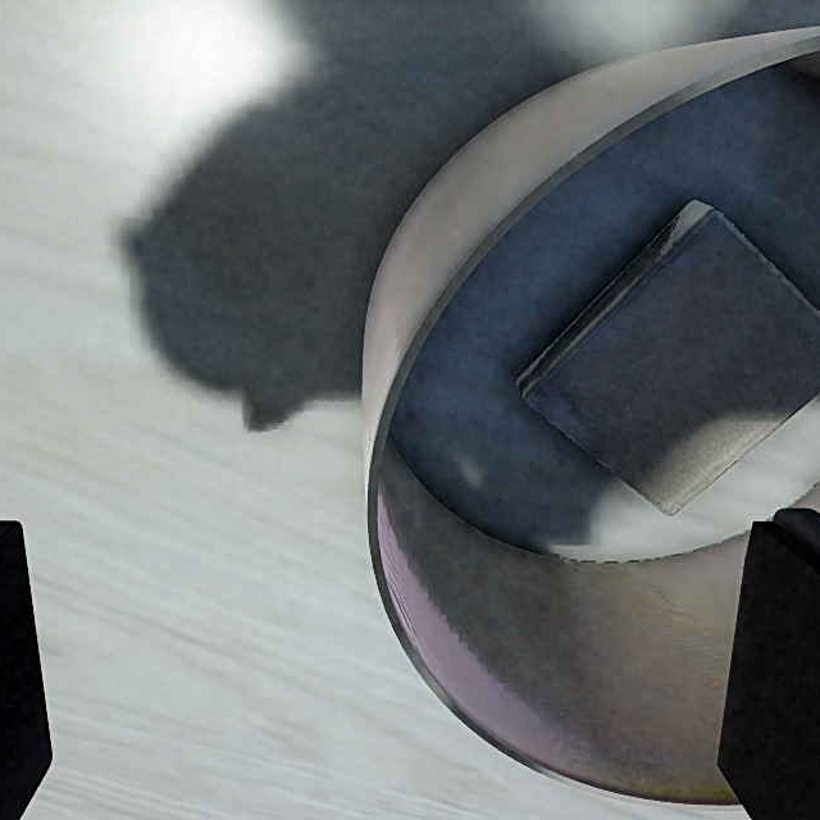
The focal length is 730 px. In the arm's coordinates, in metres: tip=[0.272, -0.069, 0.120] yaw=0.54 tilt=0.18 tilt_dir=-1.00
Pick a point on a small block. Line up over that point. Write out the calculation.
Small block: pixel (696, 338)
Going straight down, the gripper lands at: (377, 528)
Offset right in the picture ≈ 0.062 m
Offset up in the picture ≈ 0.006 m
Picture right, in the arm's axes = (cos(yaw), sin(yaw)) = (cos(0.54), sin(0.54)) = (0.858, 0.514)
Picture up, in the arm's axes = (-sin(yaw), cos(yaw)) = (-0.514, 0.858)
Move = offset right * picture right + offset up * picture up = 0.062 * (0.858, 0.514) + 0.006 * (-0.514, 0.858) = (0.050, 0.037) m
Goal = tip + move = (0.272, -0.069) + (0.050, 0.037) = (0.322, -0.032) m
Distance to move = sqrt(0.050^2 + 0.037^2) = 0.062 m
Lined up already (within 0.02 m)? 0.062 >= 0.02, so no
